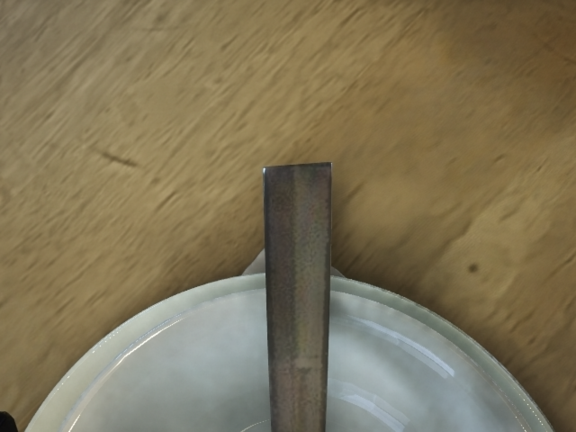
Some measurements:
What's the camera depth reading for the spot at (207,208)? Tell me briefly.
Around 23.9 centimeters.
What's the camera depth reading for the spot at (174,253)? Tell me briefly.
Around 23.6 centimeters.
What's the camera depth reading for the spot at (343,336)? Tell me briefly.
Around 18.3 centimeters.
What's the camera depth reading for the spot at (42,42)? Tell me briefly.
Around 27.0 centimeters.
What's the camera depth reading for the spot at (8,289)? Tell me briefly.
Around 24.4 centimeters.
